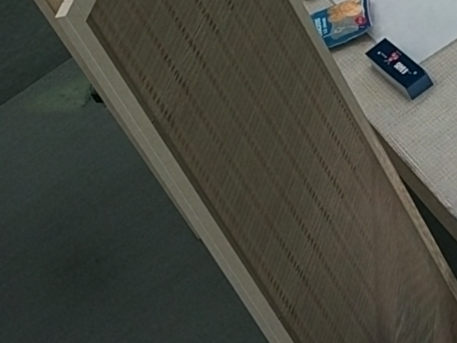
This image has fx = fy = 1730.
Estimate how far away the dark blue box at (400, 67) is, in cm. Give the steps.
Physical span ~ 6.0 cm
Endpoints: (389, 80), (409, 57)
Apparent span = sqrt((409 - 389)**2 + (80 - 57)**2) = 30 px
Distance = focal length * physical span / apparent span = 1730 * 6.0 / 30 = 346.0 cm
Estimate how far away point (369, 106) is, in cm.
327.1
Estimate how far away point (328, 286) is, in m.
2.547
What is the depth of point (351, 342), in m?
2.586
